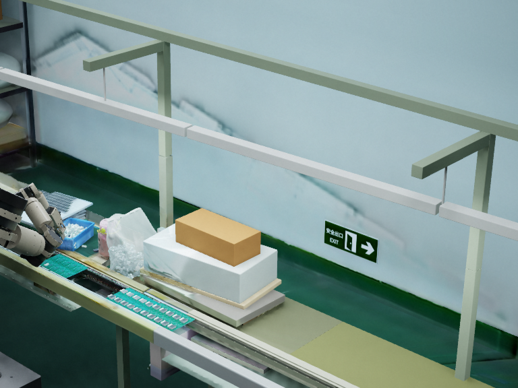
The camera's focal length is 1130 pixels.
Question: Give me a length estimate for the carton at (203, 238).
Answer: approx. 0.36 meters

